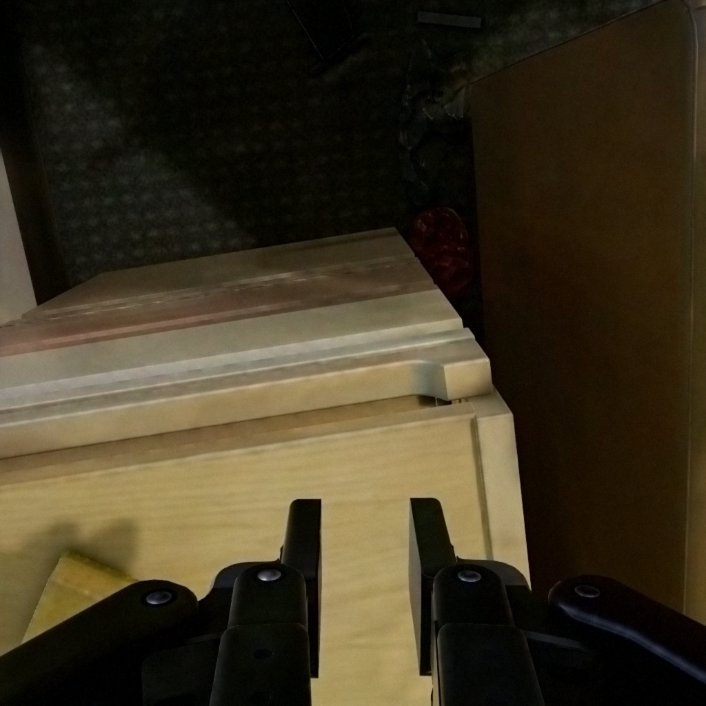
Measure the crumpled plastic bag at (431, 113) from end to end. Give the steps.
True size ≈ 19.4 cm
Opposite edges: (424, 205), (436, 56)
Apparent size = √((436 − 424)² + (205 − 56)²) = 149 px
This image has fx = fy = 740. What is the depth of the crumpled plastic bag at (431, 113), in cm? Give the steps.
Depth = focal length × true size ÷ apparent size = 740 × 19.4 ÷ 149 = 96.3 cm
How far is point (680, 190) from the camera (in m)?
0.36
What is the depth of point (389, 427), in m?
0.34
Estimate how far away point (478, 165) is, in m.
0.89
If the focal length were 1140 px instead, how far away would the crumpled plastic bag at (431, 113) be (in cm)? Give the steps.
Depth = focal length × true size ÷ apparent size = 1140 × 19.4 ÷ 149 = 148.4 cm
